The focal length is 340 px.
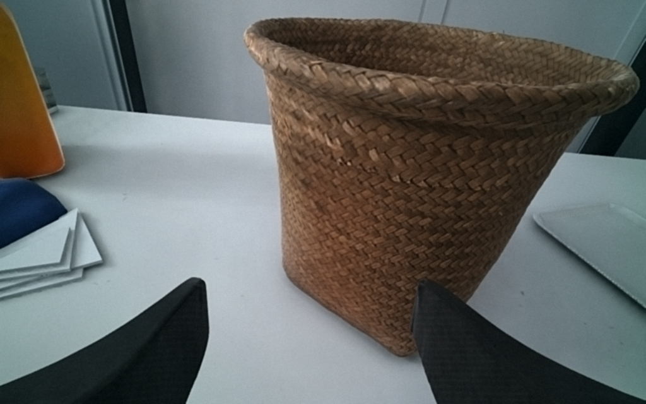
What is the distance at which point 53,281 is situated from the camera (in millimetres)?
328

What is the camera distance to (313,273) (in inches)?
11.79

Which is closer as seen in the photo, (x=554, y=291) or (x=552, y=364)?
(x=552, y=364)

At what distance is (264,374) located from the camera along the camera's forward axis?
0.915ft

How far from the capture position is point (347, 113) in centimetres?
18.3

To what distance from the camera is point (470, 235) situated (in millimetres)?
220

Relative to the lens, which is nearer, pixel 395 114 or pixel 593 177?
pixel 395 114

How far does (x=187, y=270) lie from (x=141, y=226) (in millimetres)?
99

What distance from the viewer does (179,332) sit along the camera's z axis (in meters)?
0.09

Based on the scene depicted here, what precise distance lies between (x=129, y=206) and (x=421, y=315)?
434 mm

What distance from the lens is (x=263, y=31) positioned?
24.9cm

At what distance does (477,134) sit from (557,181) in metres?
0.57

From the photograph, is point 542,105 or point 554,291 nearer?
point 542,105

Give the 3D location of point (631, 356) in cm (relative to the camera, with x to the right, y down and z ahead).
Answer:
(29.7, 14.9, 32.9)

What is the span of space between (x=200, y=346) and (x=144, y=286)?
10.89 inches

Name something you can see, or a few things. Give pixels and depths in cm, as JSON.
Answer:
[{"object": "napkin", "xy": [21, 290], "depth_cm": 31.6}, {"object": "white tray", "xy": [617, 242], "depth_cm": 47.6}, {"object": "woven basket", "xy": [397, 161], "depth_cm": 18.9}]

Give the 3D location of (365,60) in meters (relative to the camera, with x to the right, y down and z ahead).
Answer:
(0.045, -0.150, 0.364)

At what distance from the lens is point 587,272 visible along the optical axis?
0.42 m
